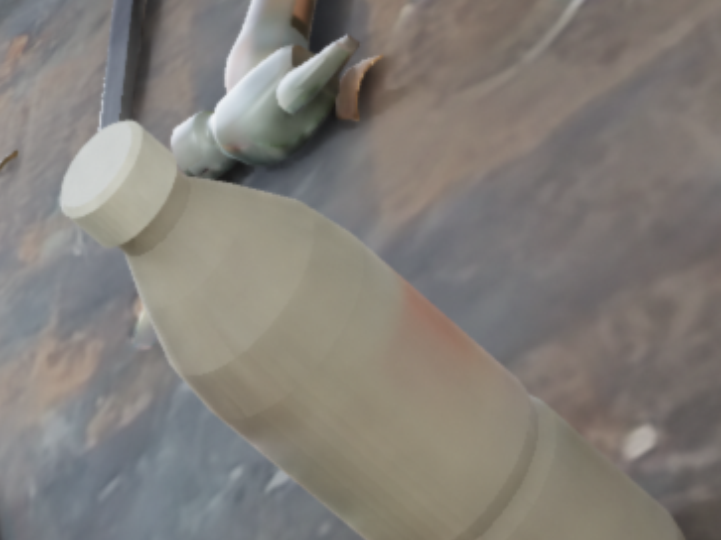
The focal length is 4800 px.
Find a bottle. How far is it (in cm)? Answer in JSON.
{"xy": [334, 390], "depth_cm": 130.1}
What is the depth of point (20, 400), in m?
1.725
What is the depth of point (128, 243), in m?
1.286
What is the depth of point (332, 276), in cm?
129.7
